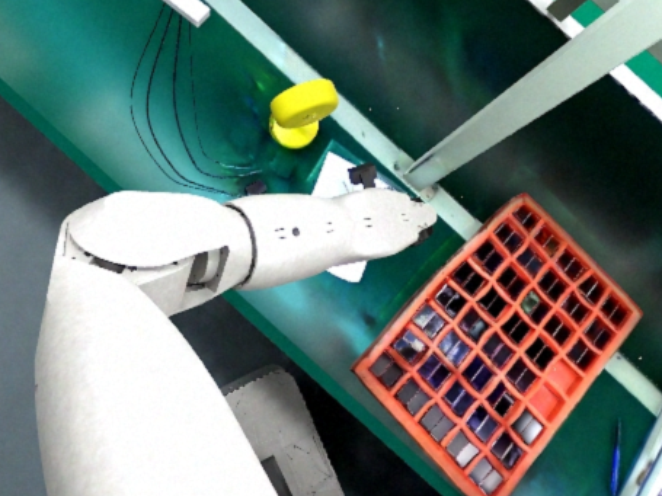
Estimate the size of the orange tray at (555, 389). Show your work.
True size ~ 50.2 cm
Edges: (416, 443), (594, 261)
Size in pixels = sqrt((594 - 416)**2 + (443 - 261)**2) = 255 px
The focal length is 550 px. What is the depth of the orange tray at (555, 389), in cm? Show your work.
Distance from the camera = focal length * true size / size in pixels = 550 * 50.2 / 255 = 108.3 cm
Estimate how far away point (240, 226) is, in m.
0.563
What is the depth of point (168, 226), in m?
0.487
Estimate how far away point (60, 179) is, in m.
1.712
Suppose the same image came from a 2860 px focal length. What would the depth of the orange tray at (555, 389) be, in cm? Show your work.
Distance from the camera = focal length * true size / size in pixels = 2860 * 50.2 / 255 = 563.0 cm
